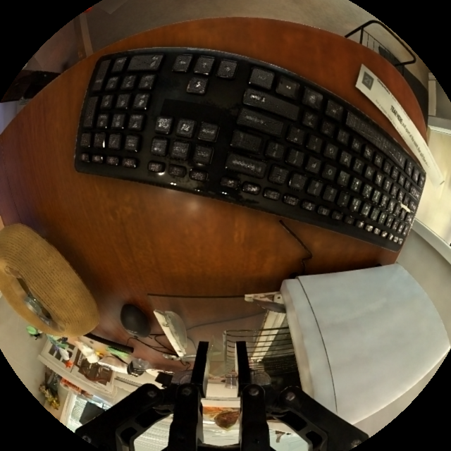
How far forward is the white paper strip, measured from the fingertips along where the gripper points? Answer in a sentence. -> Counting only the direction the gripper points, the white paper strip is ahead of the jaw tips by 1.7 inches.
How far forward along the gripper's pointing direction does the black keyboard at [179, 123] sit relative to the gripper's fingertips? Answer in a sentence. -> The forward offset of the black keyboard at [179, 123] from the gripper's fingertips along the gripper's axis is 1.8 inches.
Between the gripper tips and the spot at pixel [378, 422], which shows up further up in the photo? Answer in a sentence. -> The gripper tips are further up in the photo.
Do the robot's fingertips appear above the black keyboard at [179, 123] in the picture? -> No.
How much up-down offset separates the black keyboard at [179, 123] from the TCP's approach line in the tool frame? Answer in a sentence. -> According to the wrist camera, the black keyboard at [179, 123] sits relative to the claw's center line at 6.5 inches up.
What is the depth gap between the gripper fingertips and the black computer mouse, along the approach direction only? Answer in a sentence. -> Looking down the gripper's axis, the fingertips are behind the black computer mouse by 5.3 inches.
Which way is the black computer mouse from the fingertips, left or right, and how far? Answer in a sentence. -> The left/right gap between the gripper fingers and the black computer mouse measures 6.8 inches to the left.
